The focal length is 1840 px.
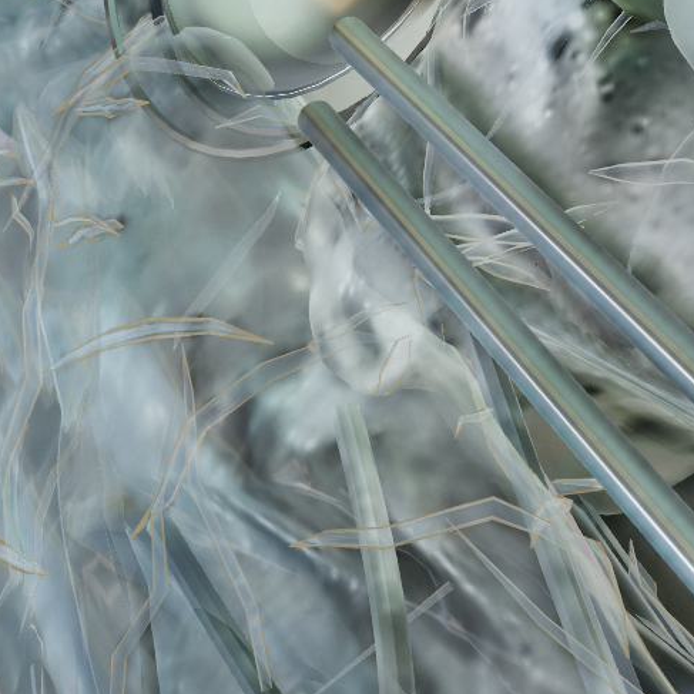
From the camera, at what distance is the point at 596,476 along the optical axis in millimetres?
393

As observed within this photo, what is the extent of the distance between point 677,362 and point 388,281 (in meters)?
0.11

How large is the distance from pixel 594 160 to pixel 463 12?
0.245ft

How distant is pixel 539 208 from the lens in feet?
1.42

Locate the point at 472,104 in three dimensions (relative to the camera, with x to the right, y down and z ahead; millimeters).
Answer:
(33, -64, 484)

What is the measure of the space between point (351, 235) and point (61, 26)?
19.5cm

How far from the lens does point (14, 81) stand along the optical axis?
67.2 cm

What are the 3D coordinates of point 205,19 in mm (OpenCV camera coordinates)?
(-48, -111, 623)

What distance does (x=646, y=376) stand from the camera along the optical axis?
41.5 cm

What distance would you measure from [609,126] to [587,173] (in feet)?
0.04

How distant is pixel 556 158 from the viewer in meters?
0.45

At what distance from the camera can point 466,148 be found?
1.494ft

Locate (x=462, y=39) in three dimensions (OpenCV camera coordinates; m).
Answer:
(0.031, -0.083, 0.492)

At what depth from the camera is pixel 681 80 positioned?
440mm

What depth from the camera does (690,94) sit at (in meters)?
0.44

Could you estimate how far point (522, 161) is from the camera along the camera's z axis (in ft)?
1.50
